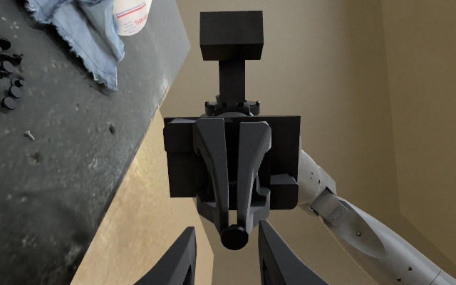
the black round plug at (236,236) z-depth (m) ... 0.104
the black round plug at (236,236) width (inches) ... 0.5
